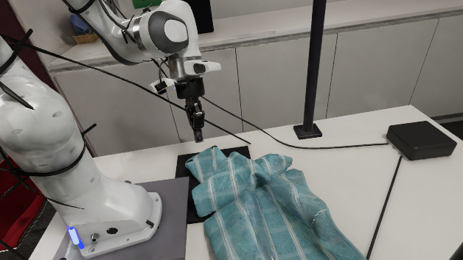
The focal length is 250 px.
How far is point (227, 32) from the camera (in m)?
1.490
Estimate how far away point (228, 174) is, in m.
0.616
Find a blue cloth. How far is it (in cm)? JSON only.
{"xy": [296, 253], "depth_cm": 52.2}
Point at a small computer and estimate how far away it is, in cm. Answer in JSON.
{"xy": [421, 138], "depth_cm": 69.6}
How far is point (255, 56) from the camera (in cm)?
146.8
